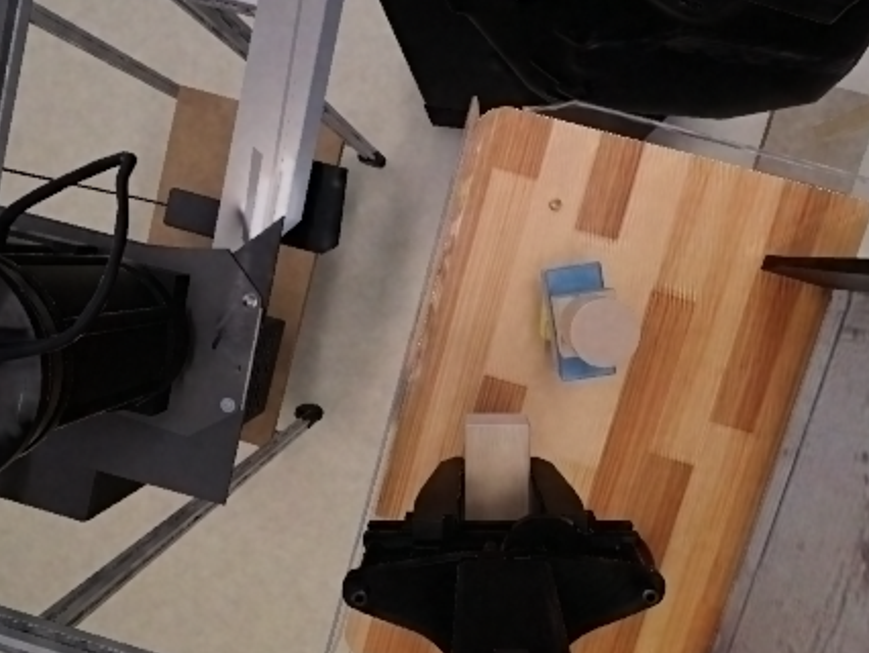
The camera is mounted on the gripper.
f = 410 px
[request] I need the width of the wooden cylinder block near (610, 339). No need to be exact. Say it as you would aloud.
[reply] four centimetres
